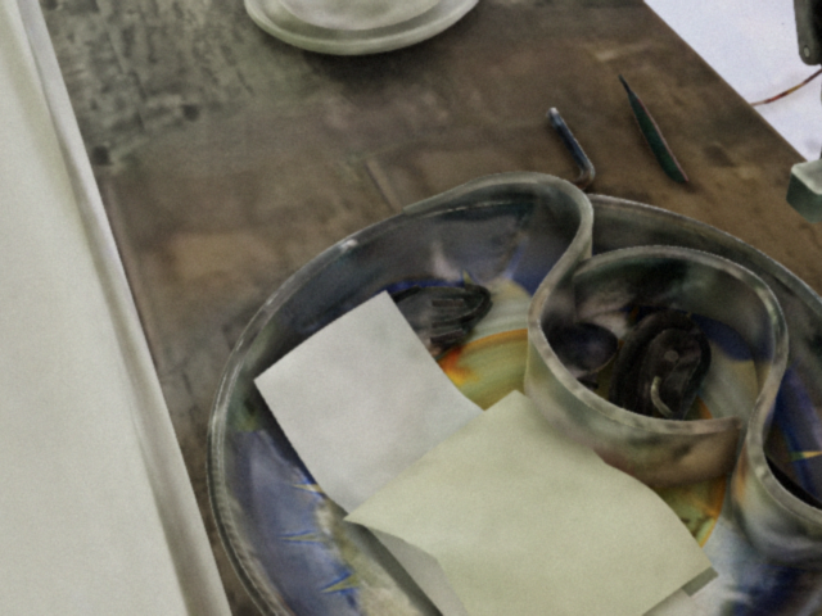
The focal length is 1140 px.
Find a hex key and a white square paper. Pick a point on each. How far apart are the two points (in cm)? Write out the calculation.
Hex key: pixel (563, 130), depth: about 63.5 cm
White square paper: pixel (369, 416), depth: about 49.6 cm
Gap across the image: about 18.1 cm
Depth gap = 63.5 - 49.6 = 13.9 cm
Total distance = sqrt(gap across the image^2 + depth gap^2) = sqrt(18.1^2 + 13.9^2) = 22.8 cm
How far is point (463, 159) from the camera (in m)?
0.639
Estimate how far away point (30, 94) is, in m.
0.603
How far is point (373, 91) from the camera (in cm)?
68.9
